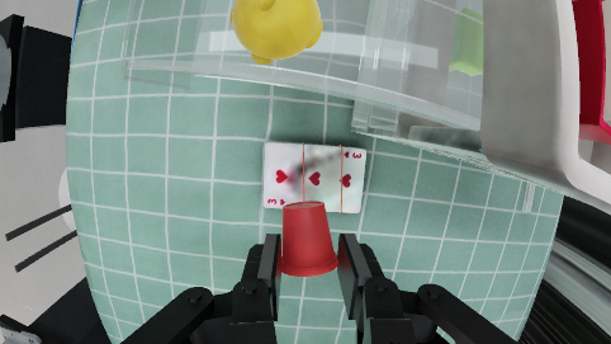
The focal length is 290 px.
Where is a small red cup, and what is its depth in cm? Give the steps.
Location: (306, 235)
Opposite edges: (282, 238), (331, 238)
Size in pixels = 331 − 282 = 49 px
True size ≈ 2.3 cm
Depth = focal length × true size ÷ size in pixels = 290 × 2.3 ÷ 49 = 13.6 cm
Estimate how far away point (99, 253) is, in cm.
27.2
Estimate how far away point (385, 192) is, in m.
0.25
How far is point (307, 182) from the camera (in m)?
0.24
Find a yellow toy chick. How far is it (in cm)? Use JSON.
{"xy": [257, 15], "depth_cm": 7.7}
